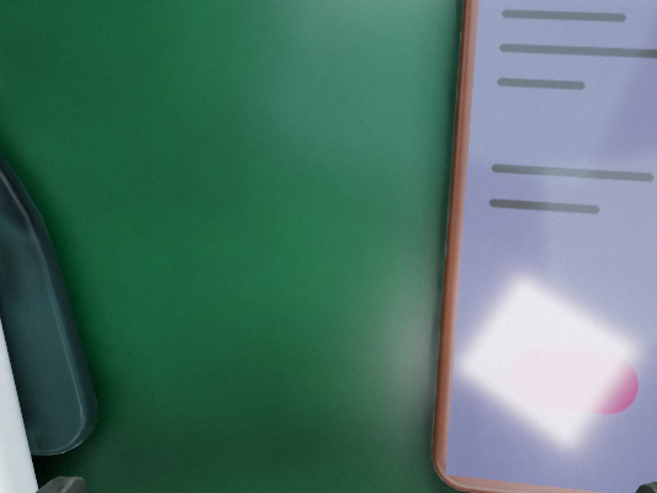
Input: Let me know the depth of the spot at (329, 15).
Output: about 17.8 cm
Input: Estimate the camera's range to the spot at (252, 462).
Output: about 17.4 cm
Input: i need the depth for the spot at (1, 360)
Output: about 16.6 cm
Input: I'd like the distance from the camera to the spot at (471, 244).
Output: about 16.1 cm
Input: Estimate the camera's range to the spot at (131, 190).
Output: about 18.2 cm
Input: Give me the range from the camera to the spot at (481, 270).
Output: about 16.0 cm
